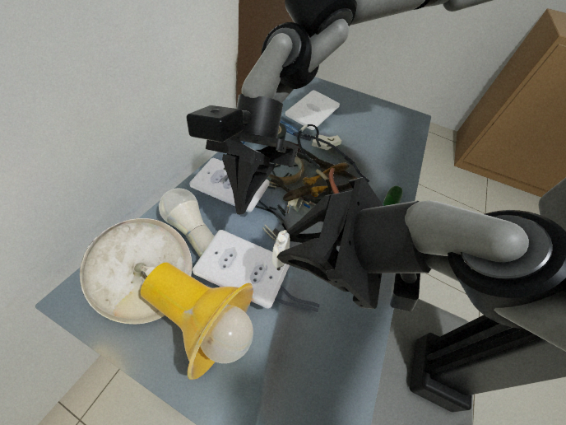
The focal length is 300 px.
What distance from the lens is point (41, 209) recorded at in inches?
21.32

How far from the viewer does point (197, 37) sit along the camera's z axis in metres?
0.695

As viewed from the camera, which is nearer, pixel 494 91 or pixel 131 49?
pixel 131 49

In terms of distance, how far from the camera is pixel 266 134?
13.90 inches

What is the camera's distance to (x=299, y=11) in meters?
0.321

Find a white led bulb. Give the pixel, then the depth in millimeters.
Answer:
(177,205), 434 millimeters

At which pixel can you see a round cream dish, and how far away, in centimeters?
[143, 267], 36.8 centimeters

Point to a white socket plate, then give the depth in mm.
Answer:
(303, 111), 685 mm

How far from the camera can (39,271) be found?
601 millimetres

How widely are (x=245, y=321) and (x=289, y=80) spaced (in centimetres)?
27.8

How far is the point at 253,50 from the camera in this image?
127.8 cm

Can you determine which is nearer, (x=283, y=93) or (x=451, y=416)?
(x=283, y=93)

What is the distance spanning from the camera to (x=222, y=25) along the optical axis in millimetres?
753

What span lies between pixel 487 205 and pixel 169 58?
1.725 m

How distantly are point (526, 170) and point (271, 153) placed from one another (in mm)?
1867

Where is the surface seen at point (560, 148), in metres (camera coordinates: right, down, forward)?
(1.385, -0.320, 1.533)

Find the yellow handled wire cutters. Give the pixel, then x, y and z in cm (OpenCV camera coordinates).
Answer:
(305, 188), at (4.0, -4.4, 54.1)

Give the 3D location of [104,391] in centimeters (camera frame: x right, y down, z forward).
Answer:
(-55.9, 55.9, 90.8)

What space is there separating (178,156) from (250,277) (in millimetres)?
562

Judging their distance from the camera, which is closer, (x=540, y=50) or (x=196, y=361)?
(x=196, y=361)

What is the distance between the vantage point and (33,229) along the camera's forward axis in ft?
1.788
